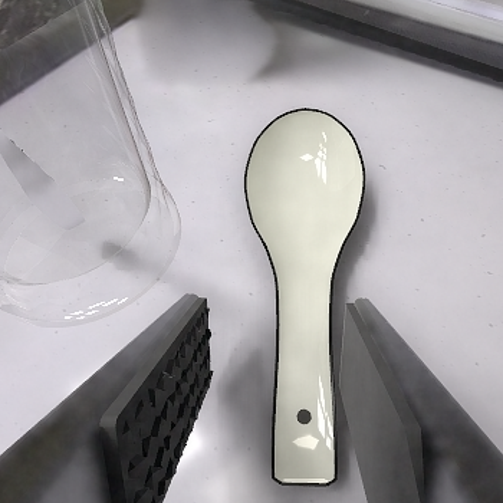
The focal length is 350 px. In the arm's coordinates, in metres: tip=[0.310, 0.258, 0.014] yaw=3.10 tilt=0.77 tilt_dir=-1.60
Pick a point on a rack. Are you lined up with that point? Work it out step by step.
Rack: at (450, 23)
Where the gripper would land, going straight down: (276, 350)
Gap right in the picture ≈ 0.075 m
Gap up in the picture ≈ 0.160 m
Picture right, in the arm's axes = (cos(yaw), sin(yaw)) = (cos(3.10), sin(3.10)) = (-0.999, 0.042)
Picture up, in the arm's axes = (-sin(yaw), cos(yaw)) = (-0.042, -0.999)
Move = gap right × picture right + gap up × picture up = 0.075 × (-0.999, 0.042) + 0.160 × (-0.042, -0.999) = (-0.082, -0.157) m
New position = tip + move = (0.310, 0.258) + (-0.082, -0.157) = (0.228, 0.101) m
Distance to move = √((-0.082)² + (-0.157)²) = 0.177 m
Lined up (within 0.02 m)? 0.177 ≥ 0.02, so no
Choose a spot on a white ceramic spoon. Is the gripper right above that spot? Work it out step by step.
White ceramic spoon: at (302, 164)
Where the gripper would land, going straight down: (276, 350)
Gap right in the picture ≈ 0.007 m
Gap up in the picture ≈ 0.079 m
Picture right, in the arm's axes = (cos(yaw), sin(yaw)) = (cos(3.10), sin(3.10)) = (-0.999, 0.042)
Picture up, in the arm's axes = (-sin(yaw), cos(yaw)) = (-0.042, -0.999)
Move = gap right × picture right + gap up × picture up = 0.007 × (-0.999, 0.042) + 0.079 × (-0.042, -0.999) = (-0.010, -0.079) m
New position = tip + move = (0.310, 0.258) + (-0.010, -0.079) = (0.300, 0.179) m
Distance to move = √((-0.010)² + (-0.079)²) = 0.080 m
Lined up (within 0.02 m)? 0.080 ≥ 0.02, so no
